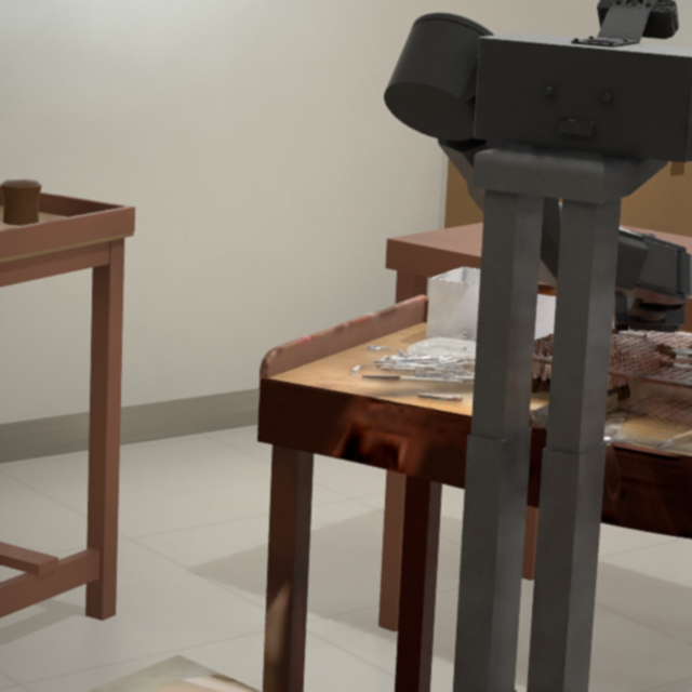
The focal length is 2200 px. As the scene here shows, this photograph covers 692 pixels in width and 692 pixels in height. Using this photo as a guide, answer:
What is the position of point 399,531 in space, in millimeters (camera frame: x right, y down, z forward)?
(108, 373, 4426)

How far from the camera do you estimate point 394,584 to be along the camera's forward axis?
14.619ft

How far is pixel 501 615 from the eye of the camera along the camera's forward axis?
8.374ft

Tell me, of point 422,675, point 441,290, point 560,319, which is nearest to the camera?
point 560,319

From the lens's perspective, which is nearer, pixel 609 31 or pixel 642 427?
pixel 609 31

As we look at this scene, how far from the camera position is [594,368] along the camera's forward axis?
2444 millimetres

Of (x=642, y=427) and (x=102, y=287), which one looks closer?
(x=642, y=427)

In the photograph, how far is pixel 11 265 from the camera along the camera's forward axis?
13.288 feet

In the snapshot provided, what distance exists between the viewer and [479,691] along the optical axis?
8.390 feet

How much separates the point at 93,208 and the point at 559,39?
196.0 centimetres

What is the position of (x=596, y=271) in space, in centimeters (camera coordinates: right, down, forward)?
(27.4, -8.1, 240.8)

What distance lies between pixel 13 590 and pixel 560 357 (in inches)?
80.45

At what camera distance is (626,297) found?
3200 millimetres

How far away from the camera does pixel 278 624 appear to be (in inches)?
127.65

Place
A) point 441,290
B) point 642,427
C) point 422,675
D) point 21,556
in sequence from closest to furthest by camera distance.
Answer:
1. point 642,427
2. point 441,290
3. point 422,675
4. point 21,556

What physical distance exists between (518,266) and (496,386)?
0.14 meters

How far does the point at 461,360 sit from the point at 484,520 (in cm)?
81.4

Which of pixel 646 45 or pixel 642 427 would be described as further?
pixel 642 427

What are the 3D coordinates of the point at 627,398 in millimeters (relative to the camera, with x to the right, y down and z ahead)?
(404, 75, 3149)

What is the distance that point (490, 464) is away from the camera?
2498mm

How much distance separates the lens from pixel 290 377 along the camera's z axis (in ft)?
10.42

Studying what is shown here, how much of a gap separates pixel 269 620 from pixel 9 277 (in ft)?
3.57

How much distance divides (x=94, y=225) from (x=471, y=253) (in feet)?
2.37
